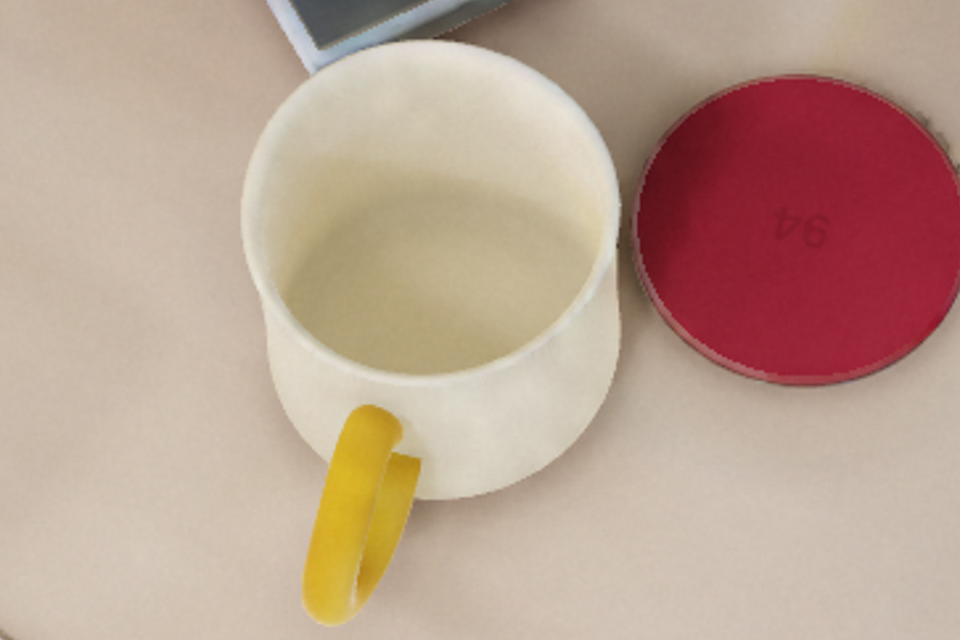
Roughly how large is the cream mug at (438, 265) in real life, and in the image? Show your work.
Actual span ≈ 12.2 cm
Edge pixels: (402, 42), (476, 494)
Span in the image = √((476 - 402)² + (494 - 42)²) = 458 px
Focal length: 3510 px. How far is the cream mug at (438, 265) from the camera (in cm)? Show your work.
Depth = focal length · actual span / span in the image = 3510 · 12.2 / 458 = 93.5 cm
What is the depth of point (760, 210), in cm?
97.5
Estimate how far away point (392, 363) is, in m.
0.956
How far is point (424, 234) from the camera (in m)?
0.972
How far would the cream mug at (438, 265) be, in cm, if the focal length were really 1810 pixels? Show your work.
Depth = focal length · actual span / span in the image = 1810 · 12.2 / 458 = 48.2 cm
